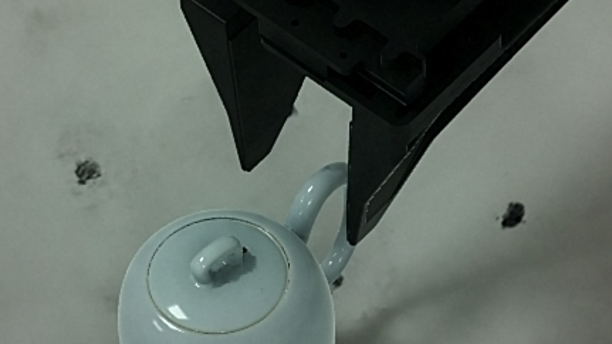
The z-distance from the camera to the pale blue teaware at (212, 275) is 1.62 meters.
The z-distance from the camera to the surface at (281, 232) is 1.64 meters.
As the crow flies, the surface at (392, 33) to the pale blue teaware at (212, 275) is 0.11 meters.
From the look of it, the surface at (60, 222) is 1.74 meters from the camera.
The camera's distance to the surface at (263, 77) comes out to 1.63 meters.
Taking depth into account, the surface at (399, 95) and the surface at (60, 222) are 0.21 meters apart.
